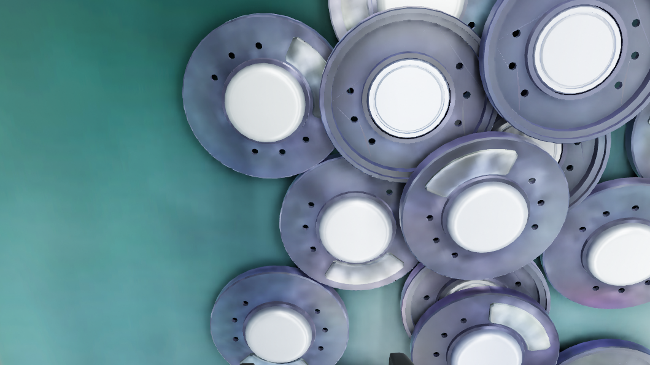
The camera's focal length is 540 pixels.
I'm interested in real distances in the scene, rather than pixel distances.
Straight-line distance, the spot at column 518, row 219 to the spot at column 376, row 102? Reply in plain English. -> The spot at column 518, row 219 and the spot at column 376, row 102 sit about 0.040 m from each other.
Straight-line distance, the spot at column 53, row 350 to the spot at column 172, row 64? Reply in plain English. -> The spot at column 53, row 350 and the spot at column 172, row 64 sit about 0.094 m from each other.
Straight-line distance, the spot at column 439, row 162 to the spot at column 193, row 292? Reply in plain English. -> The spot at column 439, row 162 and the spot at column 193, row 292 sit about 0.076 m from each other.
I'd like the distance from the camera to the spot at column 439, row 162. Reply in plain English. -> From the lens, the spot at column 439, row 162 is about 0.111 m away.
Which is more close to camera, the spot at column 518, row 219 or the spot at column 374, row 284? Reply in plain English. -> Of the spot at column 518, row 219 and the spot at column 374, row 284, the lower depth value goes to the spot at column 518, row 219.
